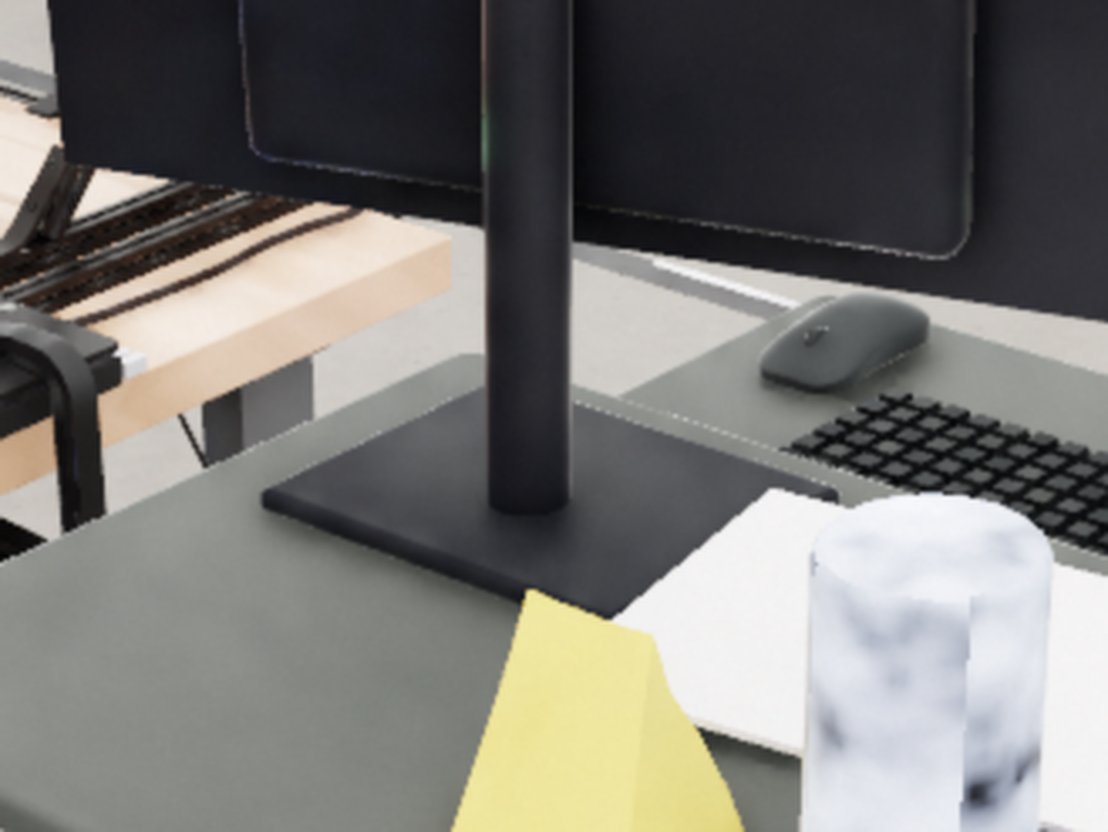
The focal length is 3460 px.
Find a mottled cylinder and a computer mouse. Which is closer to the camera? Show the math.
Mottled cylinder: pixel (958, 823), depth ~ 128.2 cm
Computer mouse: pixel (813, 345), depth ~ 198.5 cm
Compare the depths: 128.2 < 198.5
Closer to the camera: mottled cylinder
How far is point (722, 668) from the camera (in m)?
1.497
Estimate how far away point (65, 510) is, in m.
2.082
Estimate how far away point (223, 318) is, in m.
2.221
